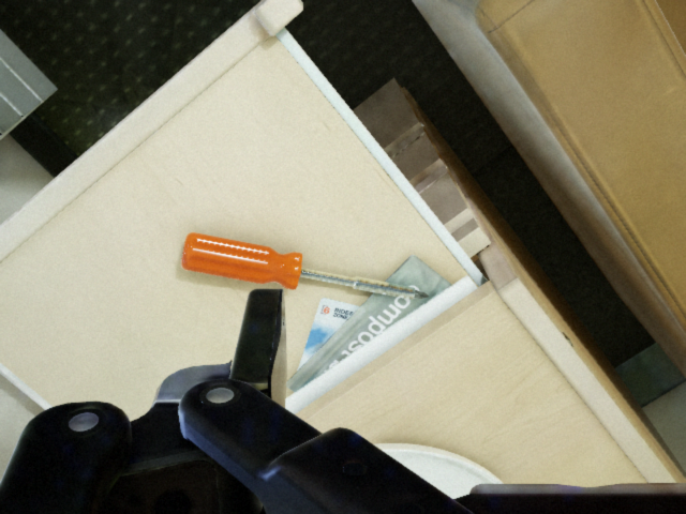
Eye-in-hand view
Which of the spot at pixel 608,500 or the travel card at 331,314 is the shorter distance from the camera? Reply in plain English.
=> Pretty sure it's the spot at pixel 608,500.
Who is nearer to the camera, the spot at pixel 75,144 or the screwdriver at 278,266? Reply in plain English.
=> The screwdriver at 278,266, I think.
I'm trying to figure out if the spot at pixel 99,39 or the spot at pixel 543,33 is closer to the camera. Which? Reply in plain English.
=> Going with the spot at pixel 543,33.
